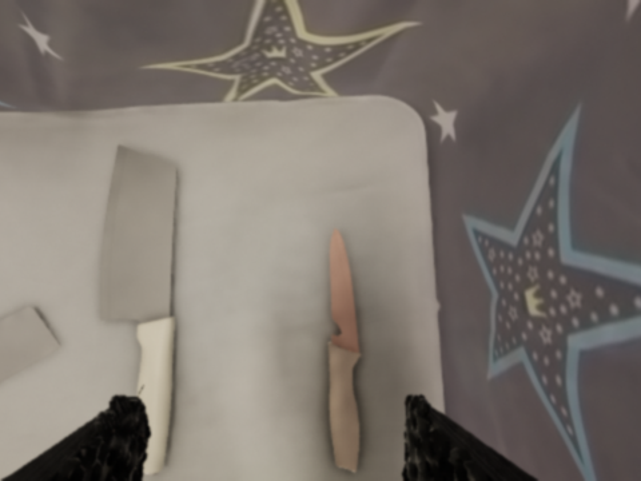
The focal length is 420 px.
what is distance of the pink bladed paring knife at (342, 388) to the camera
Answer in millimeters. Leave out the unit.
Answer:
356
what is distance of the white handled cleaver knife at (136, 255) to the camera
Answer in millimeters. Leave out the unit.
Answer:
353
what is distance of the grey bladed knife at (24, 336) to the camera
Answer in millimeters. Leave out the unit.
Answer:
340
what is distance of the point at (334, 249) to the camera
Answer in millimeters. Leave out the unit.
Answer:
375
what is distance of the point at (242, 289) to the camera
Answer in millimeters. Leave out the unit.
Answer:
367
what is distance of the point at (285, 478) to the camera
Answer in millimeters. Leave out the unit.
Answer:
357
